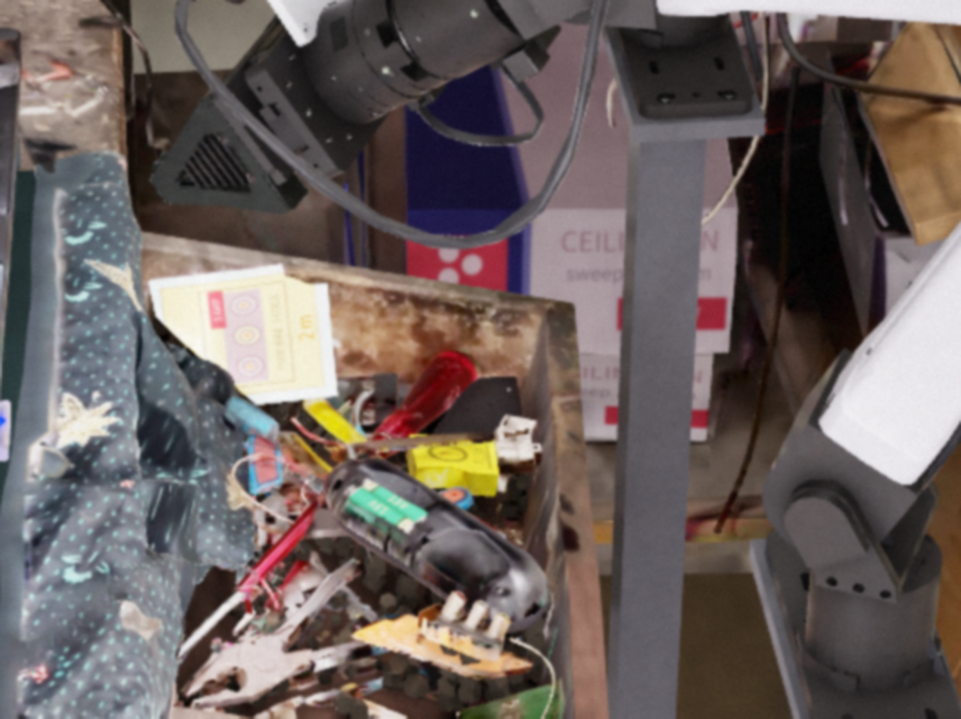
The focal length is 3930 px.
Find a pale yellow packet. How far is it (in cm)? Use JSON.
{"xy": [211, 310], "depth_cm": 239.1}
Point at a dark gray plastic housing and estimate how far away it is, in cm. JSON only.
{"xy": [466, 563], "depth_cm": 218.9}
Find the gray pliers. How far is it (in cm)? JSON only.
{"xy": [256, 658], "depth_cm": 217.1}
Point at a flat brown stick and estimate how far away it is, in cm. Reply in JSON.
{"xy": [415, 440], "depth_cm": 232.9}
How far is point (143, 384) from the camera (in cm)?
226.9
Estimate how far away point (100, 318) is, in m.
2.21
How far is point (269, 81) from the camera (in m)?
1.80
